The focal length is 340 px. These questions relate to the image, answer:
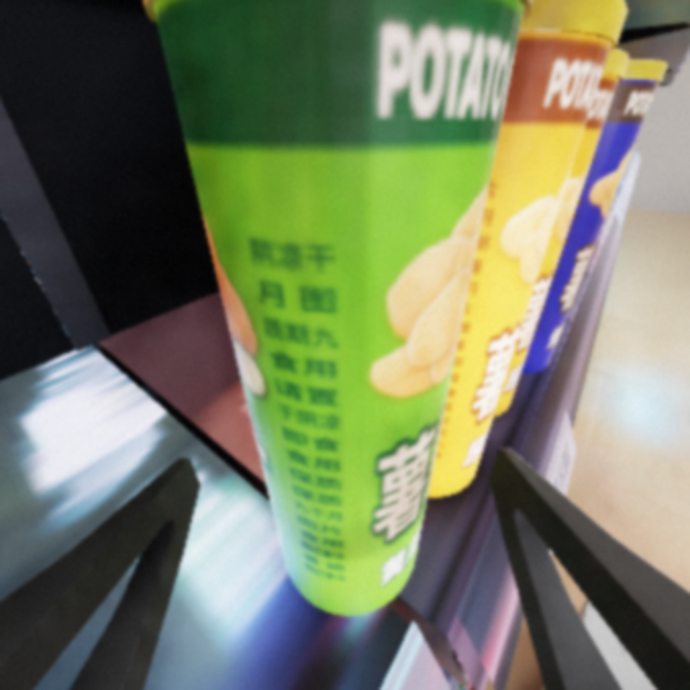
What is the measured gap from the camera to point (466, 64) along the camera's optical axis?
0.047 metres

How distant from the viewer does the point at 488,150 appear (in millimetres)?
60

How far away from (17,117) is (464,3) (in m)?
0.341

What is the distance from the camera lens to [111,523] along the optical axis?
75 mm

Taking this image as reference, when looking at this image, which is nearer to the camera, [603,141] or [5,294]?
[603,141]

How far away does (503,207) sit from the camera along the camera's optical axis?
10.2cm

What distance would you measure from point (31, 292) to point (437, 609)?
36.5 centimetres

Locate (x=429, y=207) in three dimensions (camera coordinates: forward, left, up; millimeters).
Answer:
(57, -15, 24)

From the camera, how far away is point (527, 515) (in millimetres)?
82

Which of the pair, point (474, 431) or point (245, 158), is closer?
point (245, 158)

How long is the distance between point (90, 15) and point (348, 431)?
372 millimetres

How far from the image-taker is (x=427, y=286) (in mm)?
66

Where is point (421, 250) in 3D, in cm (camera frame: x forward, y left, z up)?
(6.1, -1.5, 1.8)

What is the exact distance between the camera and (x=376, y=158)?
0.163 ft

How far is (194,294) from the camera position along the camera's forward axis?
0.399m

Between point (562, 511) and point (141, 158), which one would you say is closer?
point (562, 511)

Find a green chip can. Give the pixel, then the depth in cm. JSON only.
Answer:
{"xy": [301, 156], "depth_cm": 5.0}

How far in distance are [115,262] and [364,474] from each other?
339mm
